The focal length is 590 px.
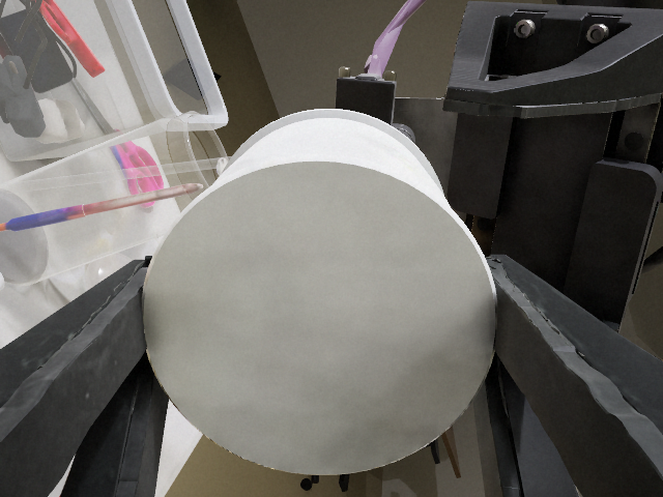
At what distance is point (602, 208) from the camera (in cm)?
19.2

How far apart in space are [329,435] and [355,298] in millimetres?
22

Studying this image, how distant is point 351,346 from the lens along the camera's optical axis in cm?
8.1

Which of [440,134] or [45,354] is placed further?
[440,134]

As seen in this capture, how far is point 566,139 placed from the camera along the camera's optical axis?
0.650 ft

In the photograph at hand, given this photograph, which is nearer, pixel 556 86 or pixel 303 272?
pixel 303 272

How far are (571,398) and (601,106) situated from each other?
0.114 metres

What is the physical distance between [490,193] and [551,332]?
0.511ft

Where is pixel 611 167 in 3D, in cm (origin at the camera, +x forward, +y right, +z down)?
(18.8, 8.8, -2.6)

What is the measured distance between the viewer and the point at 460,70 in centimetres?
14.7

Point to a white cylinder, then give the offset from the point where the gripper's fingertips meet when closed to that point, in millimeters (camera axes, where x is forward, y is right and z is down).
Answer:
(350, 282), offset (-17, 4, -2)

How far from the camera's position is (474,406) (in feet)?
0.302

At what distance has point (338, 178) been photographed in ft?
0.240

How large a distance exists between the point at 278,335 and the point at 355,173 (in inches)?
0.98

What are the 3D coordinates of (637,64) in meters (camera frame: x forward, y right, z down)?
(0.151, 0.078, -0.047)

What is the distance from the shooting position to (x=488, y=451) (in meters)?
0.085

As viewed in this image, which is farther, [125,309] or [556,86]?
[556,86]

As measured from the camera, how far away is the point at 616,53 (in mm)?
149
